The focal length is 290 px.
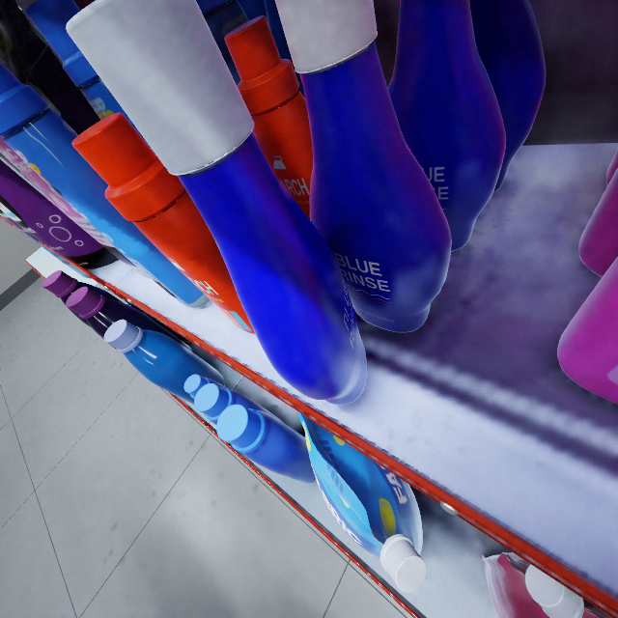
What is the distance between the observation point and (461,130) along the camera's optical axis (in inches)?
6.07

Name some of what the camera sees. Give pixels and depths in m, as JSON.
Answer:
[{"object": "blue bottle", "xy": [354, 219], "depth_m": 0.130}]

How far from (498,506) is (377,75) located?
0.190m

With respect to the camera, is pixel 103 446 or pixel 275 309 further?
pixel 103 446

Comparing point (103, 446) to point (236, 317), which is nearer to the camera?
point (236, 317)

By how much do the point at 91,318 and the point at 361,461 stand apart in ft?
1.877

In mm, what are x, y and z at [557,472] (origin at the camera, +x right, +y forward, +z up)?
(118, 136, -78)

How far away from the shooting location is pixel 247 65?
18.0 centimetres

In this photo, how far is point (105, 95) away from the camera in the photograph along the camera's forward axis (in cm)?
20.6

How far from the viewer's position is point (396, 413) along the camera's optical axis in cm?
17.5

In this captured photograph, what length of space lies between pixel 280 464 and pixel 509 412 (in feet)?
0.916

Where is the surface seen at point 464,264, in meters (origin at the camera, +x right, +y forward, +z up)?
(0.120, 0.220, 0.035)

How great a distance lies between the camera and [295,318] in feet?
0.345

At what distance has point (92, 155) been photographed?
13.6 cm

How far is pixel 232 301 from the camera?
0.209m

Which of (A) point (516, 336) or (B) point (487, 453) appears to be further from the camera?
(A) point (516, 336)

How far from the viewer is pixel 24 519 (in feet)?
3.696

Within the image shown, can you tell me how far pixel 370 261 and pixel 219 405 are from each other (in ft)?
1.109
